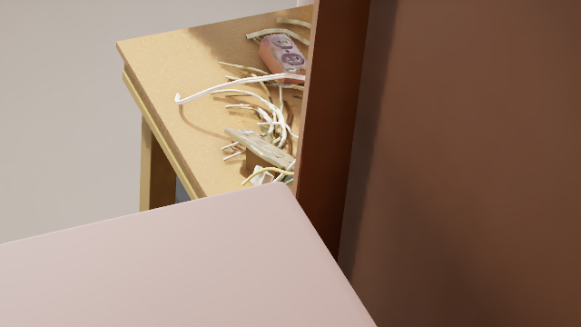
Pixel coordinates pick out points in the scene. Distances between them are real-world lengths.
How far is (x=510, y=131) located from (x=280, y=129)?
0.841 metres

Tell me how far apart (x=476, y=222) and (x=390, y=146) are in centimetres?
18.9

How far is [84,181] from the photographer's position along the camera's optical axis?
354.6 centimetres

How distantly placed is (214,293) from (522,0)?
16.94 inches

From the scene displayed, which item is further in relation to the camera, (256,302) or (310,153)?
(310,153)

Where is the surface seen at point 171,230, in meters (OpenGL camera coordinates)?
(-0.123, -0.069, -1.842)

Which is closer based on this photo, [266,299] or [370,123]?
[266,299]

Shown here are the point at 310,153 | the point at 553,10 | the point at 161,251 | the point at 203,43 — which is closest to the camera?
the point at 553,10

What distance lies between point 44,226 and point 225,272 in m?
1.686

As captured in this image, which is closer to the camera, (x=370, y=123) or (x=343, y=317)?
(x=343, y=317)

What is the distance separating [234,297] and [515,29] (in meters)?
0.392

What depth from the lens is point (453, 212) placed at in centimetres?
183.5

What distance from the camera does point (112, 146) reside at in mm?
3633

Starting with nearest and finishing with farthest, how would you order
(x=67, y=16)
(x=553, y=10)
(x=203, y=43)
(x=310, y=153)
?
(x=553, y=10), (x=310, y=153), (x=203, y=43), (x=67, y=16)

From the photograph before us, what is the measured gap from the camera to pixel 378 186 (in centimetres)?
200.1

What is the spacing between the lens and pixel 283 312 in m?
1.763

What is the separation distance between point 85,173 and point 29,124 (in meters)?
0.190

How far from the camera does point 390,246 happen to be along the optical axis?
200.3cm

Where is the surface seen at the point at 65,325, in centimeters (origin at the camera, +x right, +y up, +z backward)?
(-21.8, -15.7, -172.7)

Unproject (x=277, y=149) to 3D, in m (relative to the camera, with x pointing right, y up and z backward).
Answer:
(-0.018, 0.019, -2.416)

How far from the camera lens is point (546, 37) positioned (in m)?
1.584

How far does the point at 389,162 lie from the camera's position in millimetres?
1957

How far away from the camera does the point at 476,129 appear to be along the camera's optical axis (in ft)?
5.738
